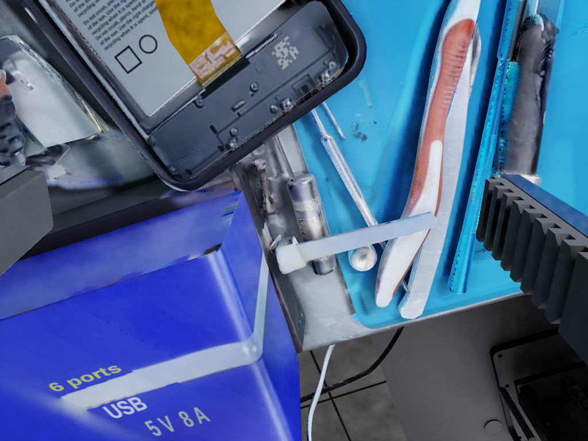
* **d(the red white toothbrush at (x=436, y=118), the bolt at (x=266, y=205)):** 75 millimeters
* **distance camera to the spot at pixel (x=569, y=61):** 199 millimeters
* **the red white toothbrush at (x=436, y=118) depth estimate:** 192 millimeters
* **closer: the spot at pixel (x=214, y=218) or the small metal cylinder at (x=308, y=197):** The spot at pixel (x=214, y=218)
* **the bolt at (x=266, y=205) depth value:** 213 millimeters
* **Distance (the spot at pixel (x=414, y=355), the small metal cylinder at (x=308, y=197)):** 648 millimeters
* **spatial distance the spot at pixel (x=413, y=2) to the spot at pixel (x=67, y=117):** 138 millimeters
